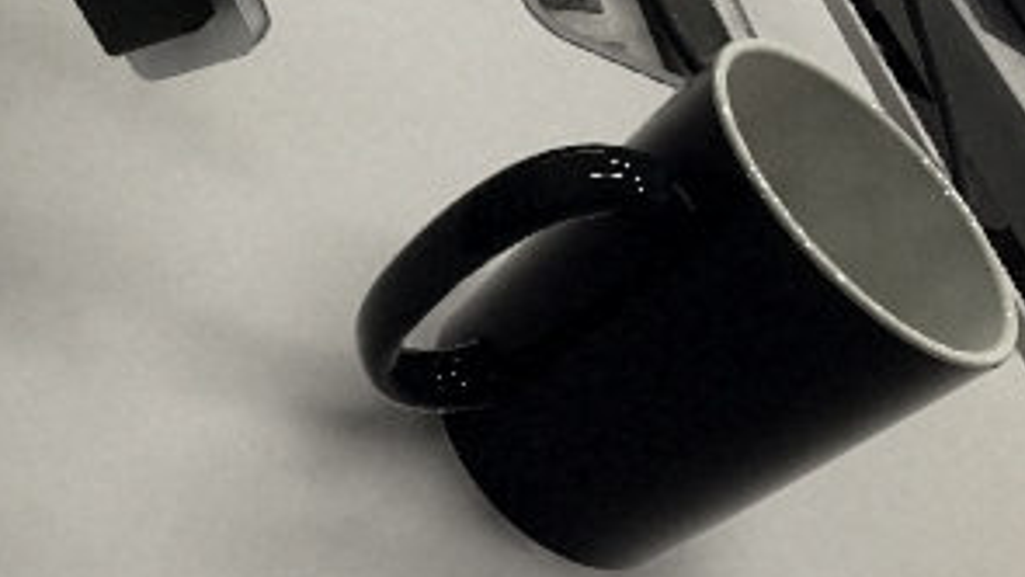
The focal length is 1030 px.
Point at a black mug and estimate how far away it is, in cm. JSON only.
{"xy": [769, 210], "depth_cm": 17.8}
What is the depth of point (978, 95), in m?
0.66
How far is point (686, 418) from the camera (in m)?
0.20
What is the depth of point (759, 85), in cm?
22.8
